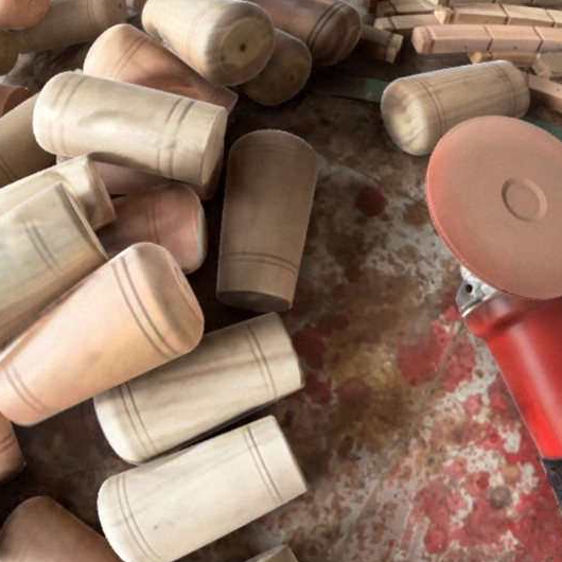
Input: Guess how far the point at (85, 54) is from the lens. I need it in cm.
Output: The photo places the point at (85, 54) at a depth of 47.9 cm.
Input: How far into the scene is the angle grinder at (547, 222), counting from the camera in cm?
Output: The distance from the camera to the angle grinder at (547, 222) is 26.7 cm.
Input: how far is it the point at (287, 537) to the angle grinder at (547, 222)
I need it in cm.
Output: The angle grinder at (547, 222) lies at a distance from the point at (287, 537) of about 27.0 cm.
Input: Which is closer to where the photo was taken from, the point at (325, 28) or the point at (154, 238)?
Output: Weighing the point at (325, 28) against the point at (154, 238) for camera distance, the nearer is the point at (154, 238).
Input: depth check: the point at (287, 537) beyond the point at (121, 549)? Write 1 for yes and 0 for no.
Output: 1
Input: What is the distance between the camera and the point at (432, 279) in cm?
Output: In this image, the depth of the point at (432, 279) is roughly 36.8 cm.
